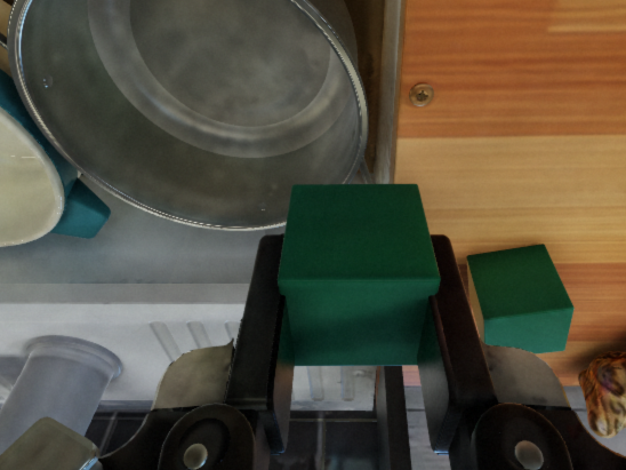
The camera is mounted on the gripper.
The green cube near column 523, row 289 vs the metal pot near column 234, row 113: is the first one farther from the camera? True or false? false
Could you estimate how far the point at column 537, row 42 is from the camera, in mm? The camera is 100 mm from the point at column 537, row 42.
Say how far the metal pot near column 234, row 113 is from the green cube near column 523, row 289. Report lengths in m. About 0.169 m apart.
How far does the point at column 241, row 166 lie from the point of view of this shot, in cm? Roughly 23.2 cm.
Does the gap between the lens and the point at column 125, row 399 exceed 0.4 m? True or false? false
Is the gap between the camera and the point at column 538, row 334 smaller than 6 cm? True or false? false
